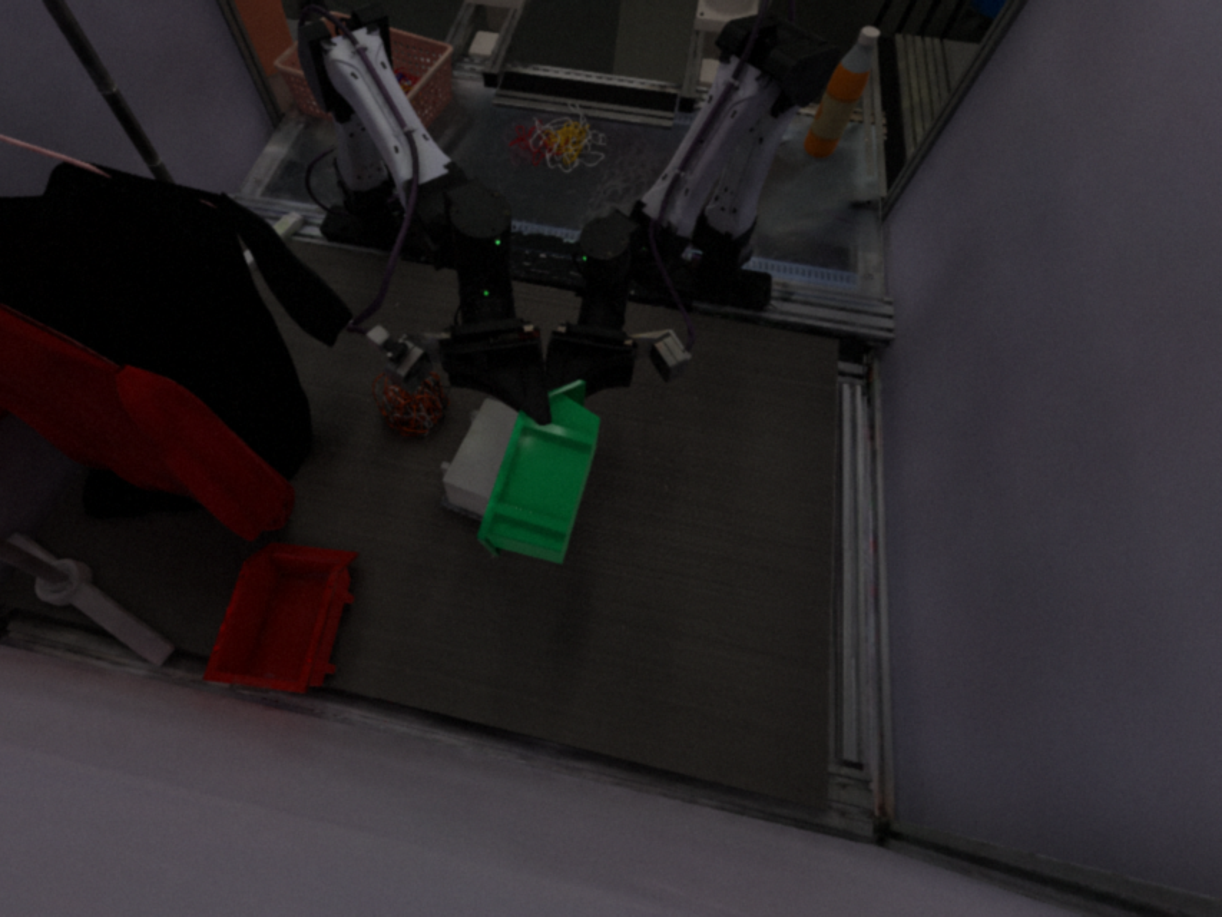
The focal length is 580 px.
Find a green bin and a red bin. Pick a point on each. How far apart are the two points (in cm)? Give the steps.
Green bin: pixel (532, 506), depth ≈ 55.2 cm
Red bin: pixel (310, 586), depth ≈ 78.7 cm
Difference across the image ≈ 33.6 cm
Depth difference = 78.7 − 55.2 = 23.5 cm
Straight-line distance = √(difference across the image² + depth difference²) = √(33.6² + 23.5²) = 41.0 cm
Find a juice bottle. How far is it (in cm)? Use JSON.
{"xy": [827, 131], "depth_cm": 111.0}
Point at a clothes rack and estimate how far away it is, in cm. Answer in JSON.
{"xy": [29, 555], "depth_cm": 69.9}
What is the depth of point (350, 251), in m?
1.052
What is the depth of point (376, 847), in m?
0.169
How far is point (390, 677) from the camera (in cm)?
74.2
